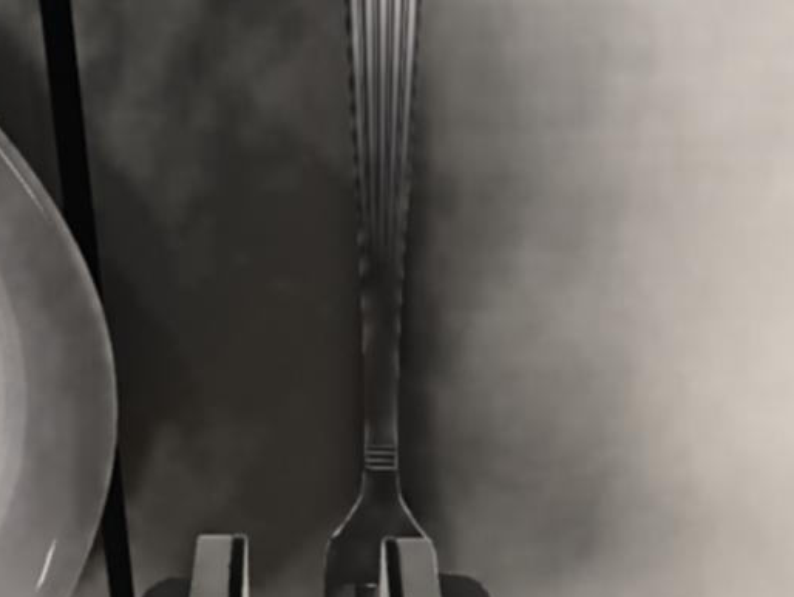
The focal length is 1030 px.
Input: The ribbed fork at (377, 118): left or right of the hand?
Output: My answer: right.
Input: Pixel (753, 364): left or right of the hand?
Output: My answer: right.
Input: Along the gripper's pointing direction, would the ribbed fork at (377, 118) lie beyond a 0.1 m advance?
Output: No.
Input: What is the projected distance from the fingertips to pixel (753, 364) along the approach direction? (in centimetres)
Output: Around 6.1 cm to go.
